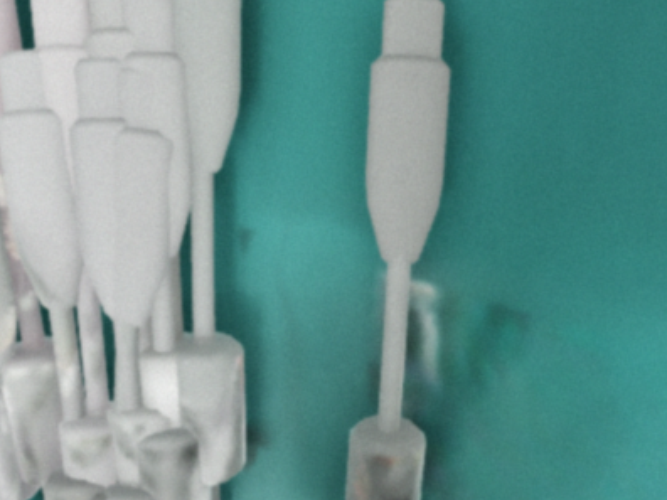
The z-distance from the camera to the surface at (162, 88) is 5.8 inches.
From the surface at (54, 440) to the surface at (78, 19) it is 3.5 inches.
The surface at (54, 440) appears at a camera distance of 6.6 inches.
